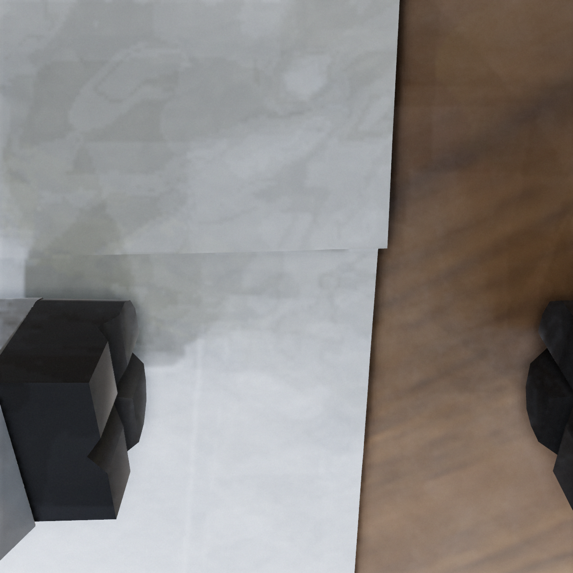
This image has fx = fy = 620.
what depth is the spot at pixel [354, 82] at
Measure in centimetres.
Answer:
6.1 centimetres
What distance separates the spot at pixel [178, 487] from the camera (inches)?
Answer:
3.6 inches
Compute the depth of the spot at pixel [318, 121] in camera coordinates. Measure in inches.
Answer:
2.5 inches
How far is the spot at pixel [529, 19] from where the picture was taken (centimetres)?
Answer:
6.1 centimetres
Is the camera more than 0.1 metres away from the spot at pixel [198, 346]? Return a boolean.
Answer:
False
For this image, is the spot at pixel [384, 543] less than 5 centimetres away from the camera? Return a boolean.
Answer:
False
